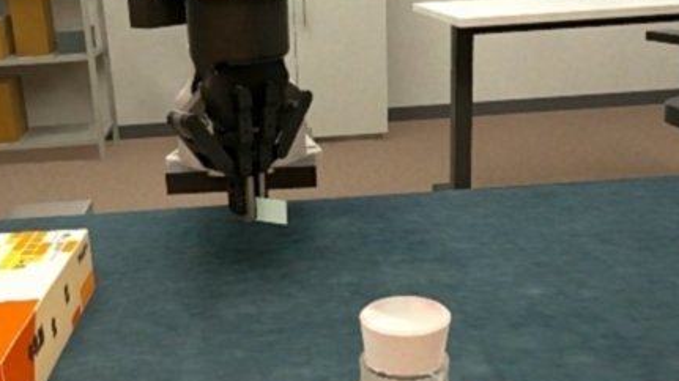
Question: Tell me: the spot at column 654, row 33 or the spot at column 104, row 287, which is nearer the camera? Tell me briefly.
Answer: The spot at column 104, row 287, I think.

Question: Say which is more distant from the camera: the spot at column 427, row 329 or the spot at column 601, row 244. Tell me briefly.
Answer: The spot at column 601, row 244, by depth.

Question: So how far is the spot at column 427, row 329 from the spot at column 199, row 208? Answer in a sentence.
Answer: It's about 643 mm.

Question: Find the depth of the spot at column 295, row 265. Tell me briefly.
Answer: Roughly 699 mm from the viewpoint.

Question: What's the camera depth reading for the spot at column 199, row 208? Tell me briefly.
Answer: 862 mm, roughly.

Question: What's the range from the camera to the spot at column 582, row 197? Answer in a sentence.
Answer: I'd estimate 855 mm.

